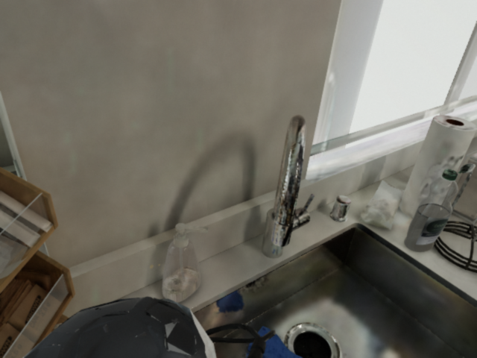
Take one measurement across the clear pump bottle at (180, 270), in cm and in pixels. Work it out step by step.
True span ~ 7.3 cm
Edge pixels: (163, 270), (199, 270)
Span in pixels = 199 - 163 = 36 px
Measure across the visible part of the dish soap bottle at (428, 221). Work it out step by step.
True span ~ 22.2 cm
Edge pixels: (413, 251), (454, 170)
Span in pixels = sqrt((454 - 413)**2 + (251 - 170)**2) = 91 px
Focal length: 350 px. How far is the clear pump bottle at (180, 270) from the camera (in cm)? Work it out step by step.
Distance from the camera = focal length * true span / span in pixels = 350 * 7.3 / 36 = 71.0 cm
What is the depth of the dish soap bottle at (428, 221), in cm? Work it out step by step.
Distance from the camera = focal length * true span / span in pixels = 350 * 22.2 / 91 = 85.4 cm
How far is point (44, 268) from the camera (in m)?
0.51
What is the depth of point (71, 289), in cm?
52.8
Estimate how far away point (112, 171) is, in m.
0.59
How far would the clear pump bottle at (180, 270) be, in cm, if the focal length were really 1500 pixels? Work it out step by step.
Distance from the camera = focal length * true span / span in pixels = 1500 * 7.3 / 36 = 304.2 cm
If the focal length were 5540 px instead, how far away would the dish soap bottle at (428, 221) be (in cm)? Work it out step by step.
Distance from the camera = focal length * true span / span in pixels = 5540 * 22.2 / 91 = 1351.5 cm
